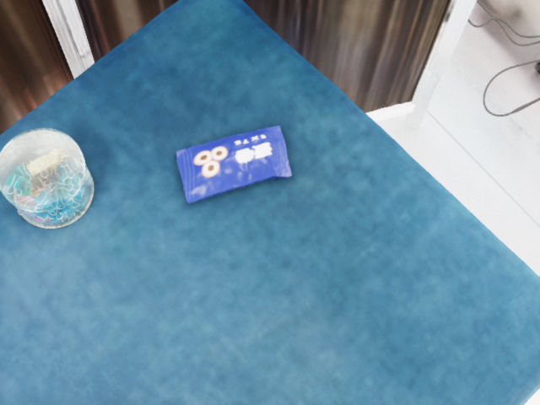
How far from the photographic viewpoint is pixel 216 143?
0.95 m

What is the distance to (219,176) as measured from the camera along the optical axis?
0.93 metres

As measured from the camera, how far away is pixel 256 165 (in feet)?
3.06

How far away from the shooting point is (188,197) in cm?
92.8

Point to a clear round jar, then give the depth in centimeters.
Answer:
(64, 219), 90.3 centimeters

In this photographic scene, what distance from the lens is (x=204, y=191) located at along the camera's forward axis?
92.6 centimetres

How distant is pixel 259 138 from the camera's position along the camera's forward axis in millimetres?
943

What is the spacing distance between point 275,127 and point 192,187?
11.9 centimetres

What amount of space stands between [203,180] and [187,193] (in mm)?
23

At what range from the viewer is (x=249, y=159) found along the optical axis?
933 mm

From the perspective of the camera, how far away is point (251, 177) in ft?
3.06

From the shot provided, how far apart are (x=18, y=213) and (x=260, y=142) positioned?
0.28 meters

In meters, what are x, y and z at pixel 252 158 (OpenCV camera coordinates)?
(-0.019, -0.049, 0.933)

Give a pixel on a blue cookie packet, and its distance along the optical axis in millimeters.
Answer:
(245,149), 937 millimeters

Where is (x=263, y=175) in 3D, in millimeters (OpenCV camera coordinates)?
(-7, -31, 934)

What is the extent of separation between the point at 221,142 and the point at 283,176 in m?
0.08
